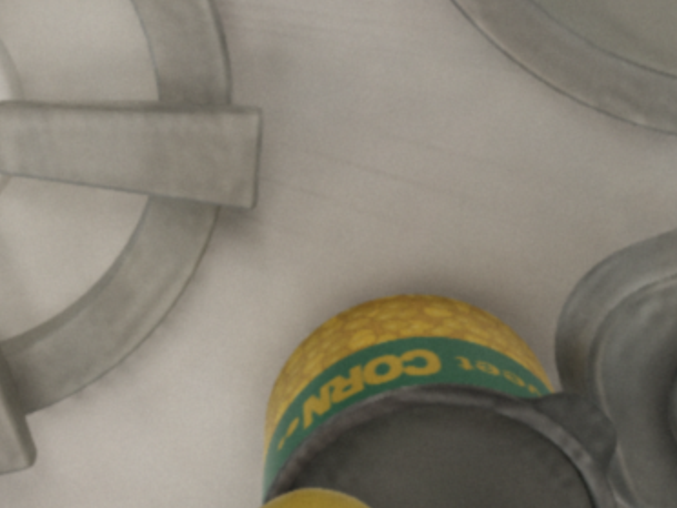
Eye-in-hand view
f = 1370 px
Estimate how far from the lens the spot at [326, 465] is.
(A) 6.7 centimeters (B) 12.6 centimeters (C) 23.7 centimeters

C

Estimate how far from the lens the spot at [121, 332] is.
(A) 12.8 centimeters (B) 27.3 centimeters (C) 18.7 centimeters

B

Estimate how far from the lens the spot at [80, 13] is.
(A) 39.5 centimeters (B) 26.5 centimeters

B

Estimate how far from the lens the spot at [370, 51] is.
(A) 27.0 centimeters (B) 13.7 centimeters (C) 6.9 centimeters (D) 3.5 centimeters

A

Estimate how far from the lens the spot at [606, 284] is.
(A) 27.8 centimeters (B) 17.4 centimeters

A

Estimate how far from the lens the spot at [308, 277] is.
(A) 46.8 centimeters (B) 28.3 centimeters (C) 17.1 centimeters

B

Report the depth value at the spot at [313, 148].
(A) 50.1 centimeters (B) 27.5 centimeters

B

